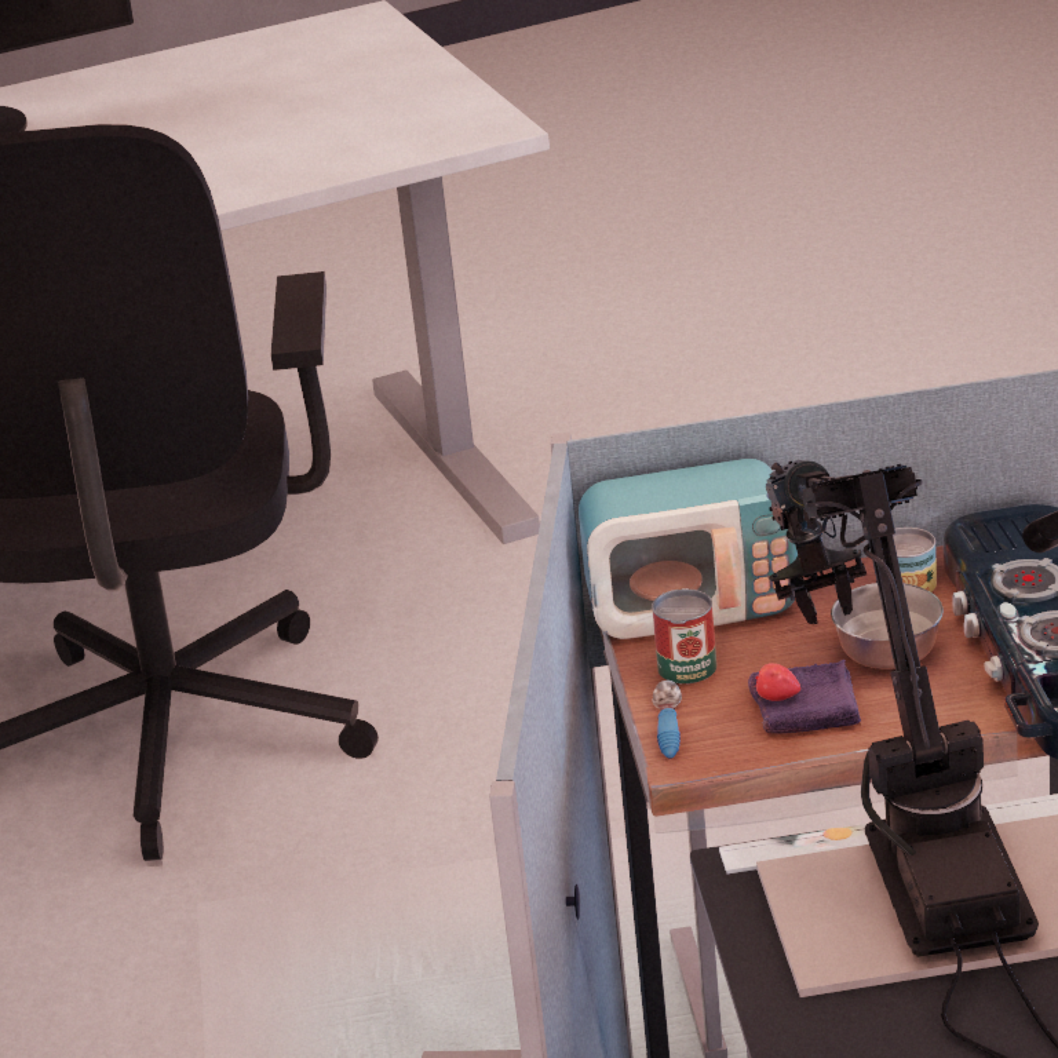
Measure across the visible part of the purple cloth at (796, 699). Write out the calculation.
Real size ≈ 10.1 cm
Edges: (757, 705), (852, 691)
Size in the image = √((852 - 757)² + (705 - 691)²) = 96 px
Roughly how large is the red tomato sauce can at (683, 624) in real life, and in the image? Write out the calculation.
Real size ≈ 10.3 cm
Edges: (680, 589), (689, 683)
Size in the image = √((689 - 680)² + (683 - 589)²) = 94 px
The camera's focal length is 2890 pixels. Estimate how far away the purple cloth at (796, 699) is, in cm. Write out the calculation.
Distance = focal length × real size / size in the image = 2890 × 10.1 / 96 = 304.1 cm
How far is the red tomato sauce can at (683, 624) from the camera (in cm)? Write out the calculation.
Distance = focal length × real size / size in the image = 2890 × 10.3 / 94 = 316.7 cm
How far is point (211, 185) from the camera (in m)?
4.46
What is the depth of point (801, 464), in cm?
296.9
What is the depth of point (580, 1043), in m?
3.13
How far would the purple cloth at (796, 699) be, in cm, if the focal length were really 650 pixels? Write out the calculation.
Distance = focal length × real size / size in the image = 650 × 10.1 / 96 = 68.4 cm
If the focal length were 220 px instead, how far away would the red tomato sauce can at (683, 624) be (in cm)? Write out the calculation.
Distance = focal length × real size / size in the image = 220 × 10.3 / 94 = 24.1 cm
